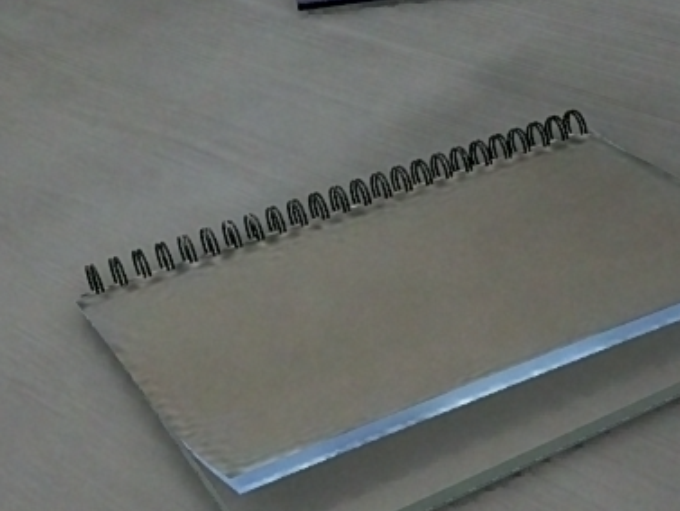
Depth estimate for the brown spiral notebook seen at column 365, row 428, please.
361 millimeters

Could you estimate how far point column 552, row 269 is from the camera?
431 millimeters

What distance separates point column 314, row 371 from the camera?
396 millimeters

Point column 670, row 414 is how far from the camera?
379 millimeters

